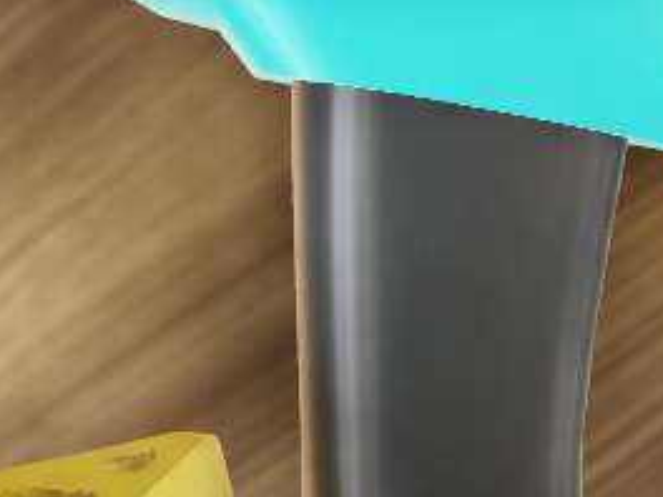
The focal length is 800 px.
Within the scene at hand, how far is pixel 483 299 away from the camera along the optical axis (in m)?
0.085

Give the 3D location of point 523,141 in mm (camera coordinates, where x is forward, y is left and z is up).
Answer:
(82, -20, 11)

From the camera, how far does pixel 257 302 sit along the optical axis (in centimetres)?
13.1

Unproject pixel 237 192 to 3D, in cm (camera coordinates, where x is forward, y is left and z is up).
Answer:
(12.8, 1.5, 0.9)

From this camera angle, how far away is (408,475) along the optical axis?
88mm

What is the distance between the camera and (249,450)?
134mm

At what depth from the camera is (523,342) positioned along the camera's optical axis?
0.087 m

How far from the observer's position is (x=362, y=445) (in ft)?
0.287

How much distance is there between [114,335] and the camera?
130mm

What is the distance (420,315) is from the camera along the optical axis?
84 mm

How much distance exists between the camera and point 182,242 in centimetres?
12.9
